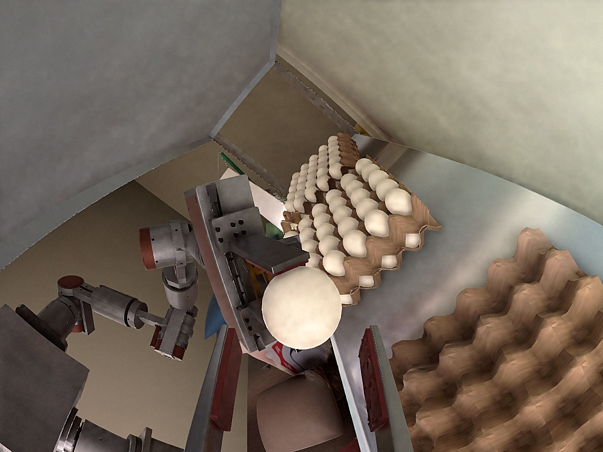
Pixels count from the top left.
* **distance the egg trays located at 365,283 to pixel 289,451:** 1494mm
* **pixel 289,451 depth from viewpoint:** 1196mm
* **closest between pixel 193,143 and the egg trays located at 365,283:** the egg trays located at 365,283
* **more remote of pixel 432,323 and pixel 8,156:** pixel 432,323
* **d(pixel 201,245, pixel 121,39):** 210mm
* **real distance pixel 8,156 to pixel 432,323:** 427mm
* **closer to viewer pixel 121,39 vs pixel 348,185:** pixel 121,39
